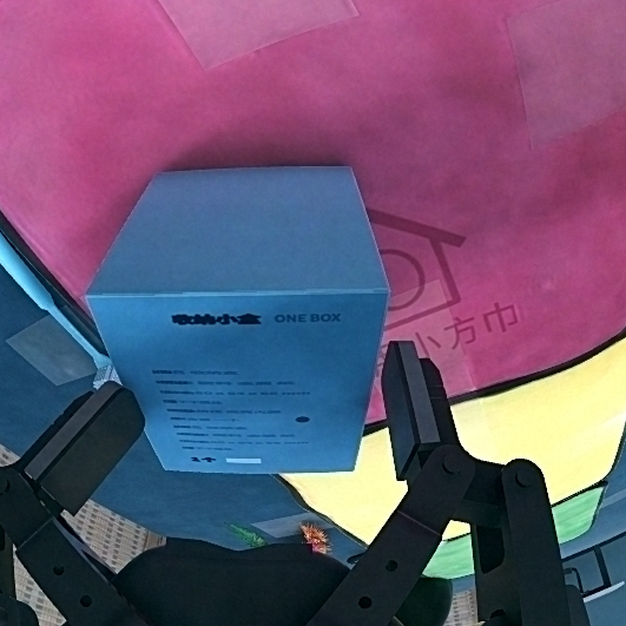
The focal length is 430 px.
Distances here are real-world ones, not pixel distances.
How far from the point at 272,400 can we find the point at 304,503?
252 mm

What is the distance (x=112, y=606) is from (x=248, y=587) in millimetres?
27

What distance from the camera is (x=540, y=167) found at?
0.486 ft

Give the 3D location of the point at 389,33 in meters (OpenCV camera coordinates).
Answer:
(0.026, -0.089, 0.115)

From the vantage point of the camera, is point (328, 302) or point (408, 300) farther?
point (408, 300)

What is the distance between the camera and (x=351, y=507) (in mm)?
344

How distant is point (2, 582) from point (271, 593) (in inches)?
2.86

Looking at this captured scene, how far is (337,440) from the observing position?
13.3 centimetres

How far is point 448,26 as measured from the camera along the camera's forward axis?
0.369ft

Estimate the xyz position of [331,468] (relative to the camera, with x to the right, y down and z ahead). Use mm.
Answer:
(7, 56, 147)

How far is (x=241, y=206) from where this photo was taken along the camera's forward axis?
0.120 metres

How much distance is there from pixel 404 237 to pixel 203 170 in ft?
0.273

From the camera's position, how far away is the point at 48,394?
0.239 meters

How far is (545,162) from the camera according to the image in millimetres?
146

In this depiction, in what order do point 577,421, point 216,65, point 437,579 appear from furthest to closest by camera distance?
point 437,579, point 577,421, point 216,65

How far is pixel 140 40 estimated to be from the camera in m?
0.110

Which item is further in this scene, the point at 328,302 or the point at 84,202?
the point at 84,202
